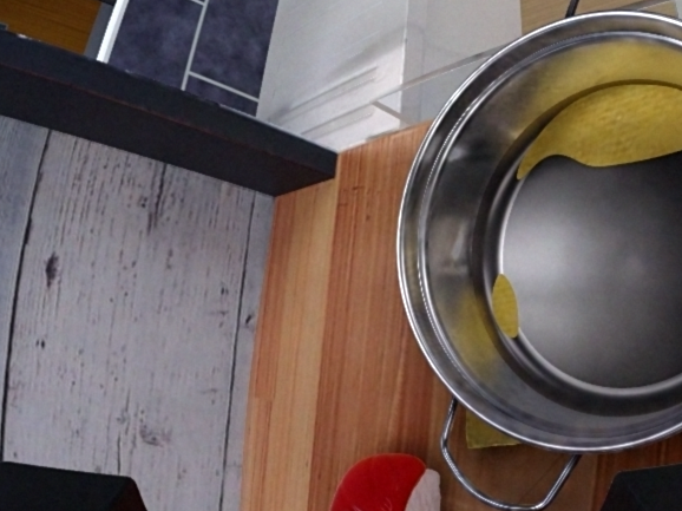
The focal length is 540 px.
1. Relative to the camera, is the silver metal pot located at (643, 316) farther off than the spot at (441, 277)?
no
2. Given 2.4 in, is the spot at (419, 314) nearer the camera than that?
no
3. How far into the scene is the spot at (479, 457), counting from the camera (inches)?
6.0 in
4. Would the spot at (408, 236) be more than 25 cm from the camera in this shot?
no
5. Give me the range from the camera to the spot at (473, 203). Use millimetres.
153 mm
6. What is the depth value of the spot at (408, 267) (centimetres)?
14.0 cm
